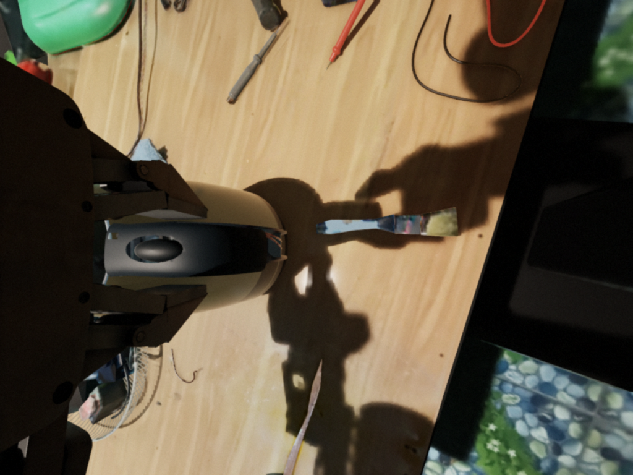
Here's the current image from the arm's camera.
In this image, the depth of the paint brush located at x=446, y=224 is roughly 26.2 centimeters.
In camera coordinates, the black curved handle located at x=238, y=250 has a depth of 16.2 centimeters.
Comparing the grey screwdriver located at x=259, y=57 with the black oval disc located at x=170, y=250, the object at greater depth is the grey screwdriver.
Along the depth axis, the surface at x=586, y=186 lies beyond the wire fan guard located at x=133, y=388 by 16.4 centimeters.
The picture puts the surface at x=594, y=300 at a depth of 55.0 centimeters.
